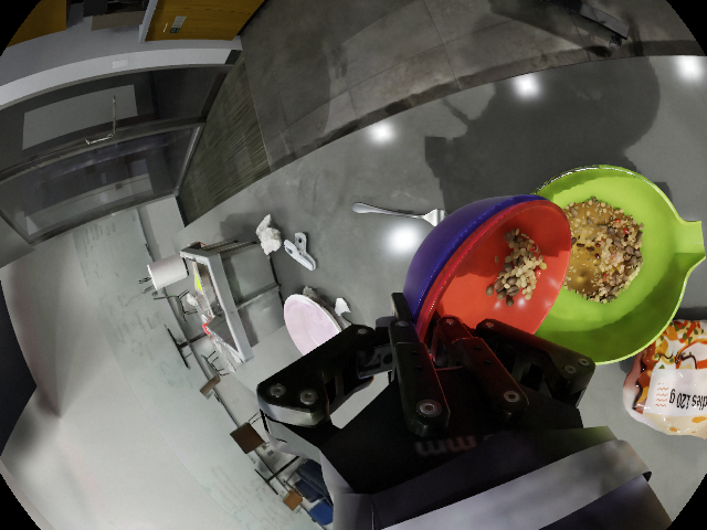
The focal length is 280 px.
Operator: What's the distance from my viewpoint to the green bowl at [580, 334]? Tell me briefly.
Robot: Depth: 23.1 cm.
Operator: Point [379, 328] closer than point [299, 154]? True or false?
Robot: True.
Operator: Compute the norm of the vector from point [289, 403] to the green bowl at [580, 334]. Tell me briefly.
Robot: About 31.0 cm, straight-line.
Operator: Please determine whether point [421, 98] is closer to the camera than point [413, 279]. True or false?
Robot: False.
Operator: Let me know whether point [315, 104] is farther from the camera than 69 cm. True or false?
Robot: True.
